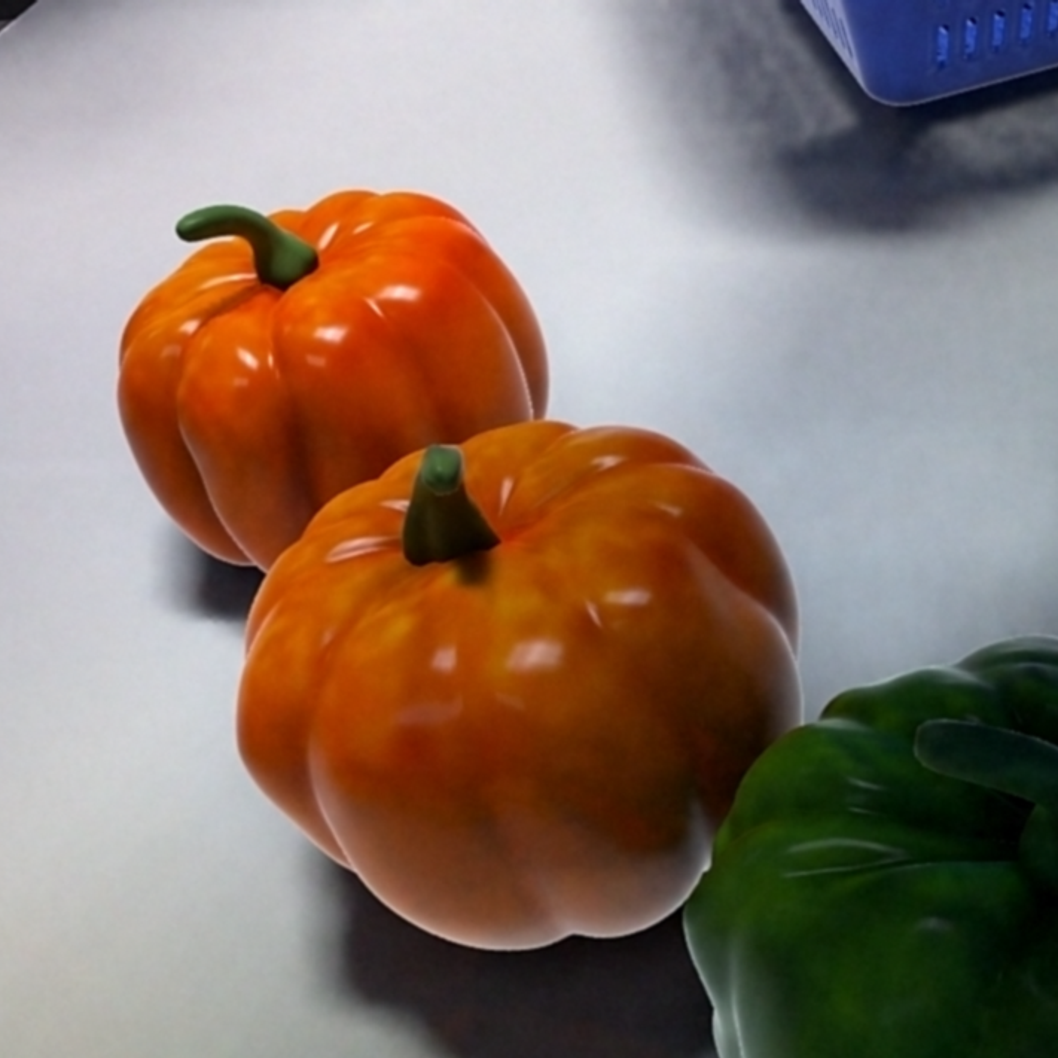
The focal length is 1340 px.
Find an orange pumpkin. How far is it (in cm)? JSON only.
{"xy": [426, 709], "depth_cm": 16.4}
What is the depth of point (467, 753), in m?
0.163
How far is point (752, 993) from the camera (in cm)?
13.9
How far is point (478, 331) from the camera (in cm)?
24.9
